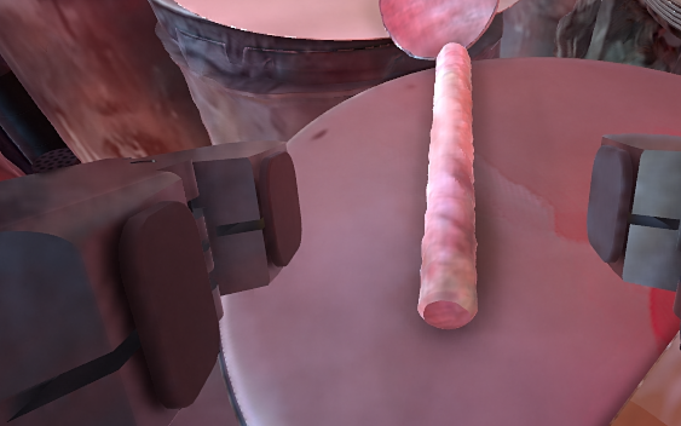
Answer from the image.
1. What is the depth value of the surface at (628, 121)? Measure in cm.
28.1 cm
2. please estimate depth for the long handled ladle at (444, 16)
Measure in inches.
13.6 in
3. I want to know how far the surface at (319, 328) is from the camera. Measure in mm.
195 mm
